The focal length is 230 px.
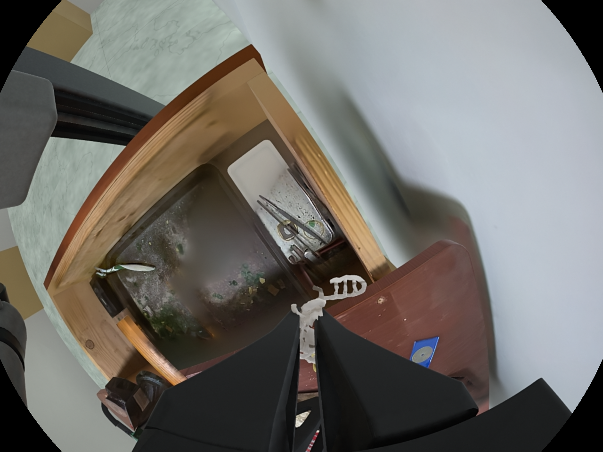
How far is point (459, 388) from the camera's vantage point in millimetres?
24

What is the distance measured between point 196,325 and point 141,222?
22.6 cm

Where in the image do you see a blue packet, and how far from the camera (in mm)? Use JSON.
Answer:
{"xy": [422, 358], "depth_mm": 199}

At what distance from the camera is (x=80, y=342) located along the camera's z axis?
0.900 ft

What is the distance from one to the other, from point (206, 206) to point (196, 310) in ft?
0.66

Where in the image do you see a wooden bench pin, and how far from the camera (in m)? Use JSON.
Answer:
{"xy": [152, 353], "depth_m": 0.202}

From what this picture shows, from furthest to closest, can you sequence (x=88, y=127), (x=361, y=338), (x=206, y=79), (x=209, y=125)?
(x=88, y=127) → (x=209, y=125) → (x=206, y=79) → (x=361, y=338)

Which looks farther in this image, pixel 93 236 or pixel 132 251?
pixel 132 251

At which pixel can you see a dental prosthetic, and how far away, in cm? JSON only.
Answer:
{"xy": [308, 348], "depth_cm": 9.2}

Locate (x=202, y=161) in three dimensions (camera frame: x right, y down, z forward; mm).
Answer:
(-155, -100, 322)

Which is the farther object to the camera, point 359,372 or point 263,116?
point 263,116

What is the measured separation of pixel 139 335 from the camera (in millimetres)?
200

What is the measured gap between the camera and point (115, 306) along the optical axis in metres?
0.36

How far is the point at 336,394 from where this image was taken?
0.07m

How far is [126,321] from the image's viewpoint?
19.5 cm

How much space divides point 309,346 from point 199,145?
0.27m

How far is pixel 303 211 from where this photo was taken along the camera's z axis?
13.57 inches

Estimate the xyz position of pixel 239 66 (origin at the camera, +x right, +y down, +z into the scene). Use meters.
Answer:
(-0.063, -0.162, 0.185)

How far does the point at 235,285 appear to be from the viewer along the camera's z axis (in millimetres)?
371

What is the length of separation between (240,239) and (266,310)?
0.443ft
